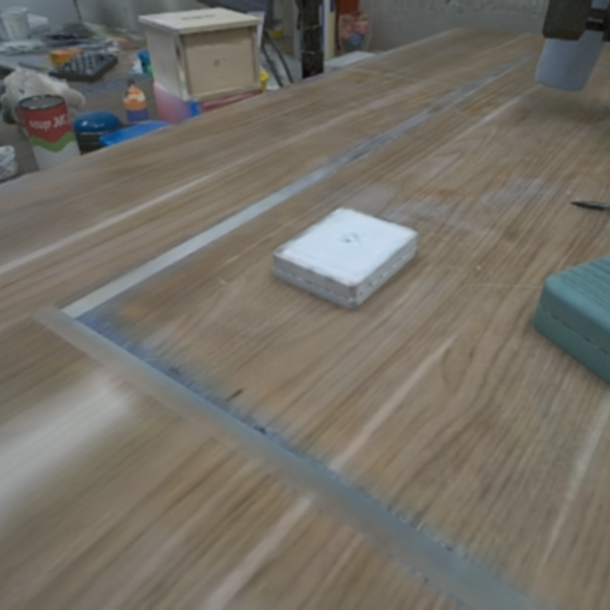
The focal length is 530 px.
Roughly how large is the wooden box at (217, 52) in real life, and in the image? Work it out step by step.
Physical size ≈ 19.1 cm
Edge pixels: (149, 59), (258, 48)
Size in pixels = sqrt((258 - 149)^2 + (59 - 48)^2) = 110 px
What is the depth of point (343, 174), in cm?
60.6
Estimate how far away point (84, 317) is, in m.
0.40
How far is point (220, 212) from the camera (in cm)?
53.2
